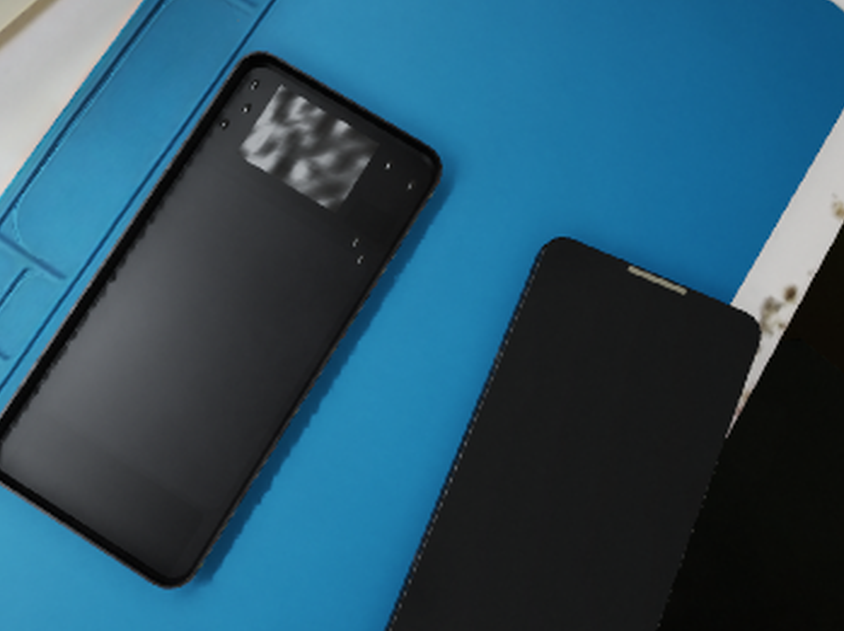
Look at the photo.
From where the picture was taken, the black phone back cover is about 26.0 cm away.
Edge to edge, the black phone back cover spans 7.3 cm.
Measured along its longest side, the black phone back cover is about 15.4 cm.
